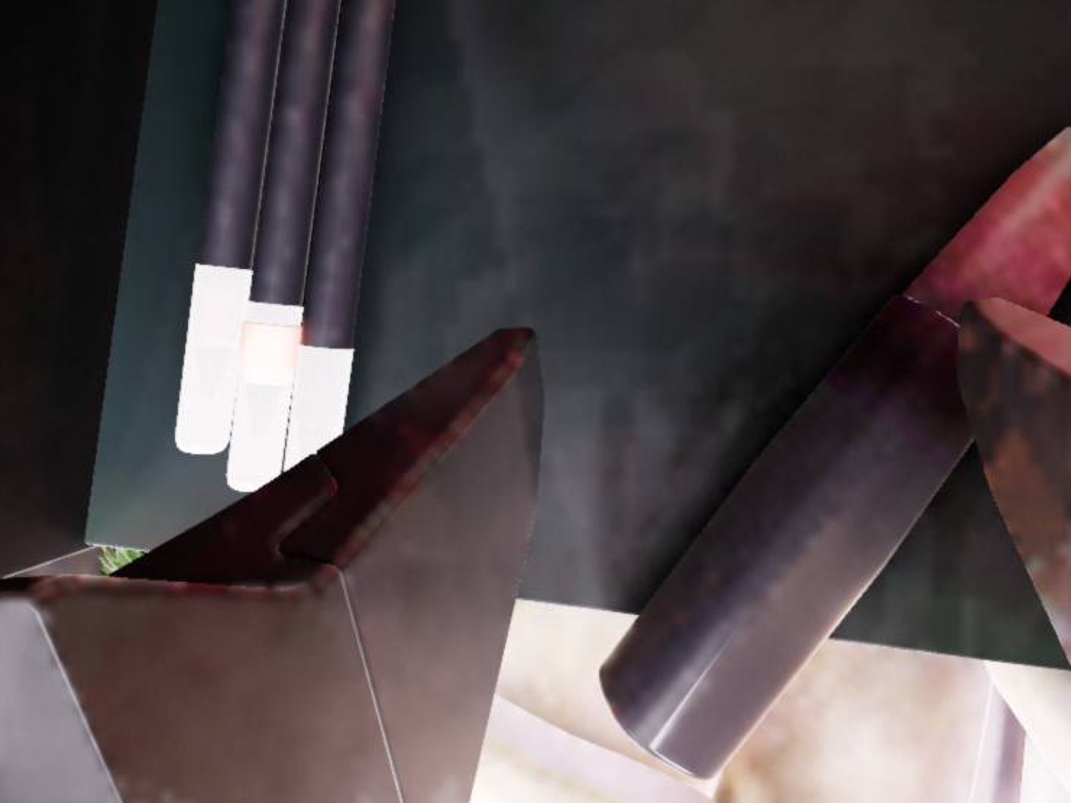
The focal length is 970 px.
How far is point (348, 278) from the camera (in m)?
0.155
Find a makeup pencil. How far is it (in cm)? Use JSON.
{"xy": [306, 97], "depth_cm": 15.6}
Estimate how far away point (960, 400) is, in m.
0.135
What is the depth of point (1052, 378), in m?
0.085
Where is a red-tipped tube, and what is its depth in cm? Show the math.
Location: (903, 433)
Endpoints: (734, 487), (866, 587)
Size in pixels = √((866 - 734)² + (587 - 487)²) = 166 px
Physical size ≈ 2.3 cm
Depth = focal length · physical size / size in pixels = 970 · 2.3 / 166 = 13.4 cm
